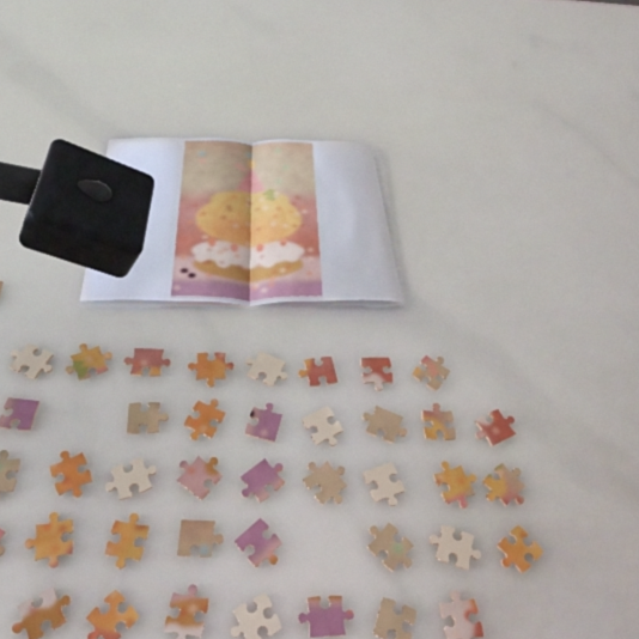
the surface at x=183, y=189 rearward offset from the surface at x=438, y=411 ... 3 in
distance between the surface at x=456, y=481 and the surface at x=195, y=280 ... 8 in
real distance the surface at x=207, y=176 to the surface at x=501, y=565 ... 12 in
farther from camera (the surface at x=456, y=481 vs the surface at x=207, y=176) ... the surface at x=207, y=176
the surface at x=501, y=565 depth (from camera) ... 13 in
depth reading for the surface at x=195, y=280 ... 16 in
distance camera to the surface at x=46, y=243 ... 9 in
the surface at x=183, y=189 → the surface at x=438, y=411 length ... 9 in
